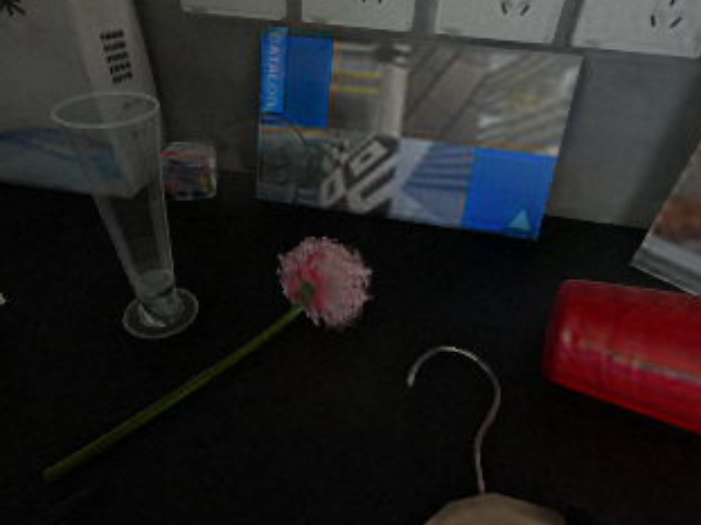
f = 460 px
Projected onto the approach axis, the distance from the fingertips to the spot at (485, 424) comes to 132 millimetres.
The lateral offset of the pink artificial flower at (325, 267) from the gripper fingertips is 12 millimetres to the left.
Along the gripper's own axes, the blue patterned rectangle at (492, 147) is offset from the fingertips by 118 millimetres to the right, 66 millimetres up and 308 millimetres forward.
The spot at (391, 43) lies roughly 352 millimetres from the fingertips.
The approach depth from the fingertips to the clear drinking glass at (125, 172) is about 145 millimetres.
To reach the clear drinking glass, the hand has to go left.
